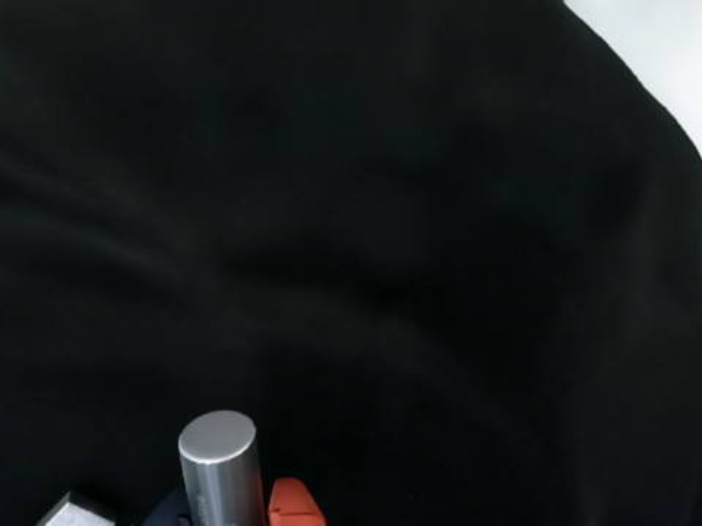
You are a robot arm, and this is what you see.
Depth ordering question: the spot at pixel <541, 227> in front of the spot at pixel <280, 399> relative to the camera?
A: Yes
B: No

A

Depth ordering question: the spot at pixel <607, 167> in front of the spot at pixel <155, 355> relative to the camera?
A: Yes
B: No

A

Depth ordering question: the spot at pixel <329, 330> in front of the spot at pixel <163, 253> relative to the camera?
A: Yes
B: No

B

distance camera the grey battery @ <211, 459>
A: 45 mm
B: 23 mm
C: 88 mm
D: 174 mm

C

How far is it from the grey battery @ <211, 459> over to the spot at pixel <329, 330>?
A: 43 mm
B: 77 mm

A

